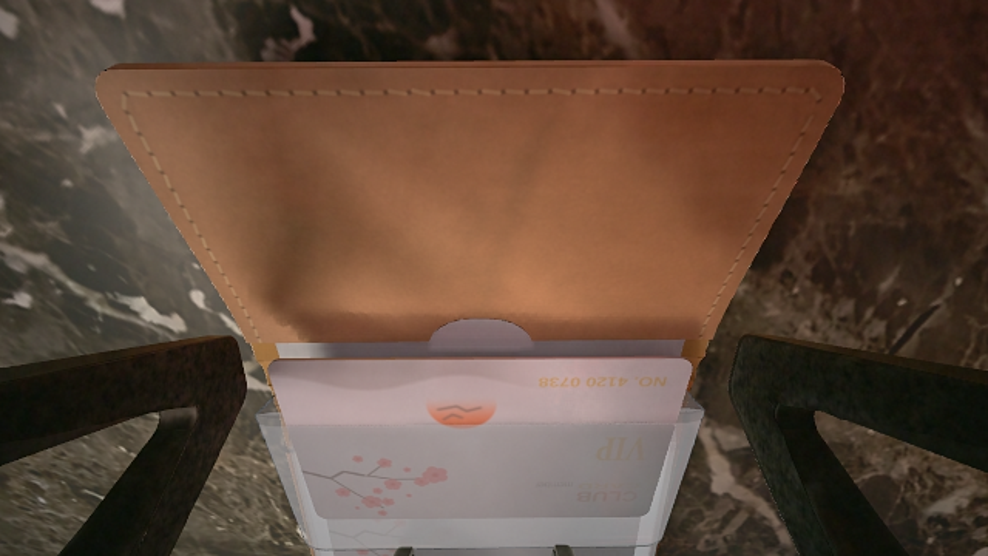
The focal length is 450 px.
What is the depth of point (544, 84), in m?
0.062
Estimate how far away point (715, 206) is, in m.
0.076
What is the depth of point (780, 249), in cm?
10.0
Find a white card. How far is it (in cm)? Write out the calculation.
Position in the image: (368, 396)
Opposite edges: (275, 392), (686, 388)
Span in pixels = √((686 - 275)² + (392 - 388)²) = 411 px
Actual span ≈ 8.5 cm
Distance from the camera = focal length · actual span / span in pixels = 450 · 8.5 / 411 = 9.3 cm
